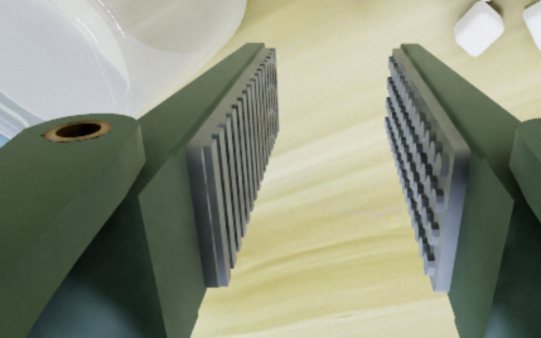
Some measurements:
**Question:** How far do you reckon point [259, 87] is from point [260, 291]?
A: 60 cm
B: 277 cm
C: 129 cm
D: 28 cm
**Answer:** D

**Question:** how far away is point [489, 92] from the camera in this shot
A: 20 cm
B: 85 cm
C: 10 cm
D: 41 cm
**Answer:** A

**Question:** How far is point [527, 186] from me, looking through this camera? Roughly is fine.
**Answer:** 4 cm.

